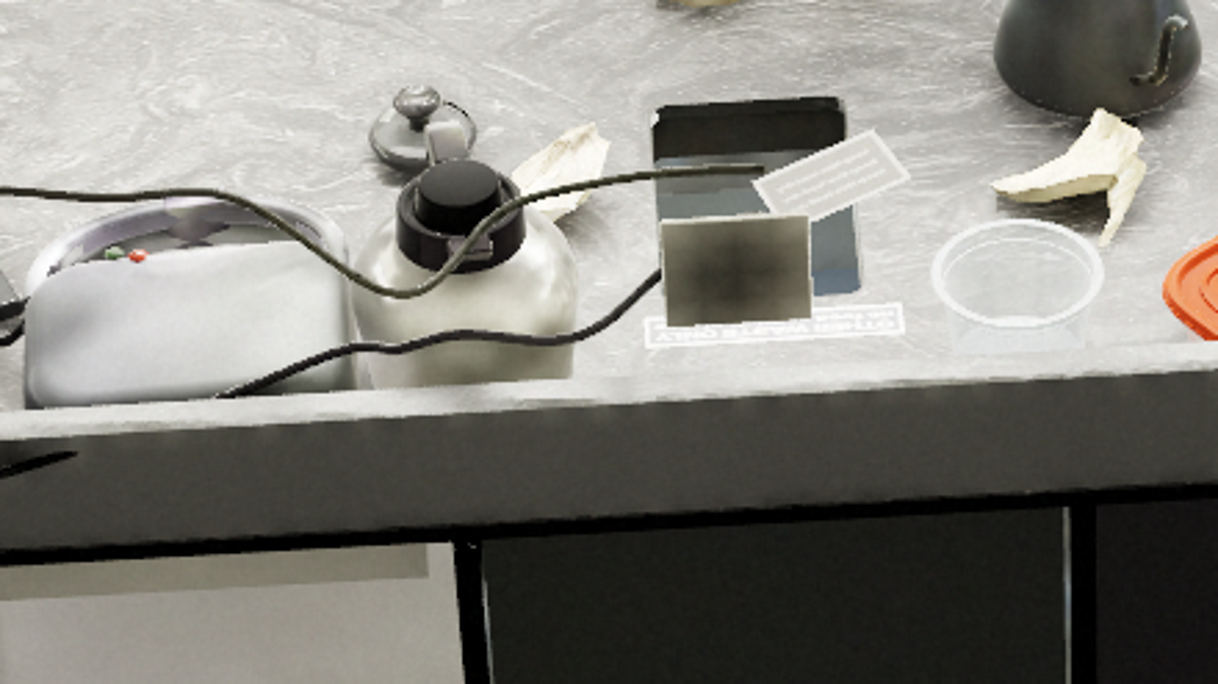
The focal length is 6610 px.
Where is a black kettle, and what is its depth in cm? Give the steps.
Position in the image: (1136, 37)
Edges: (1007, 1), (1187, 1)
Size in pixels = 1187 − 1007 = 180 px
True size ≈ 13.0 cm
Distance from the camera = focal length × true size / size in pixels = 6610 × 13.0 / 180 = 477.4 cm
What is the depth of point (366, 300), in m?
4.545
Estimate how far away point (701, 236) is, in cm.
436.9
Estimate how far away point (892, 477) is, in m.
4.483
